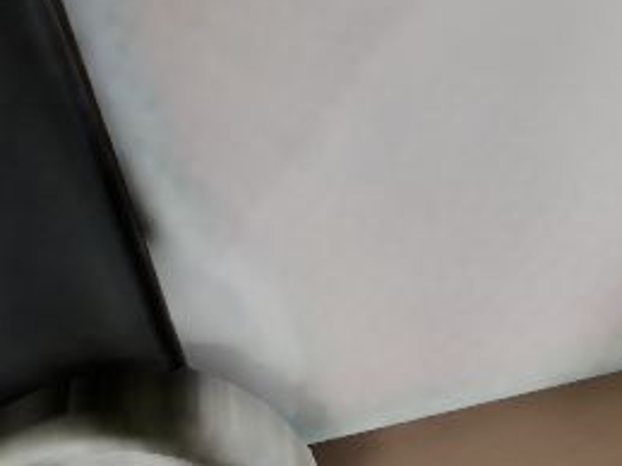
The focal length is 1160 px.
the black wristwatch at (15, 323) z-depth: 8.9 centimeters.
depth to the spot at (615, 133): 8.9 centimeters.
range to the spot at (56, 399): 9.0 centimeters.
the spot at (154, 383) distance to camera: 9.1 centimeters.
